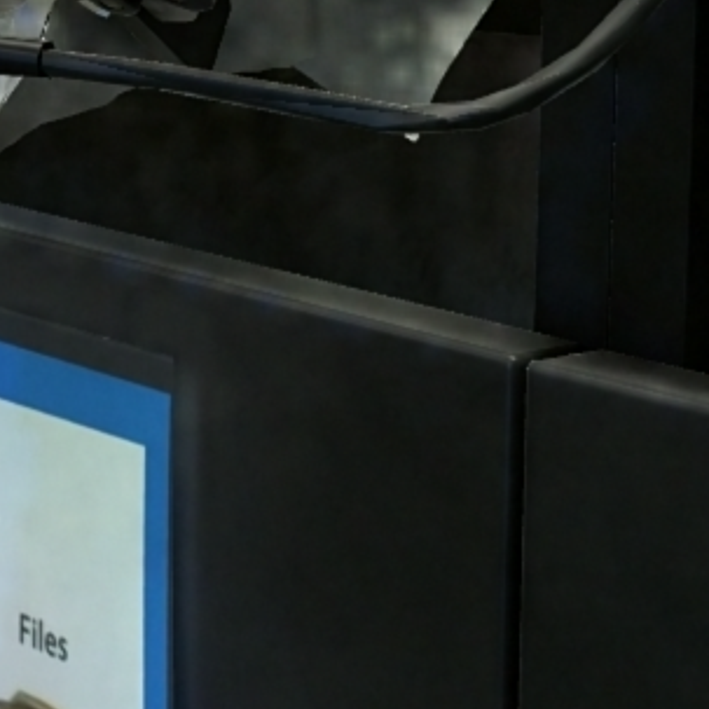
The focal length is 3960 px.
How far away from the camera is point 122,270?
80.0 cm

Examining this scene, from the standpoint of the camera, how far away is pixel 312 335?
757mm

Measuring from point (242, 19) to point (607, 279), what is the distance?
0.165 meters

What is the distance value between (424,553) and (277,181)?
46.9 cm

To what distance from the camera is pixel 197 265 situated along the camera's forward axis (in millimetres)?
795

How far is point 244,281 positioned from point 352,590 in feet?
0.219

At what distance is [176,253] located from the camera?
807mm

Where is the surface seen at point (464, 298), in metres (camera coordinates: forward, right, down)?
(1.246, 0.035, -0.018)

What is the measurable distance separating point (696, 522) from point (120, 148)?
49.7 cm

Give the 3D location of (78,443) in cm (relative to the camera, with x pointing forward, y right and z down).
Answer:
(81.7, -5.7, 1.8)

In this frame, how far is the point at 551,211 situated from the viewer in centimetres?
73.6

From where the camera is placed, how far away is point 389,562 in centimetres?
74.9

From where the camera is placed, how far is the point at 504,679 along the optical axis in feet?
2.392

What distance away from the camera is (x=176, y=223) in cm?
117.5

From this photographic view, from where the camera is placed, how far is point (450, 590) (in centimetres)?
73.6

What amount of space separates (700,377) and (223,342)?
116 millimetres

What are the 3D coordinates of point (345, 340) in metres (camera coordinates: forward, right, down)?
(0.750, -0.002, -0.003)
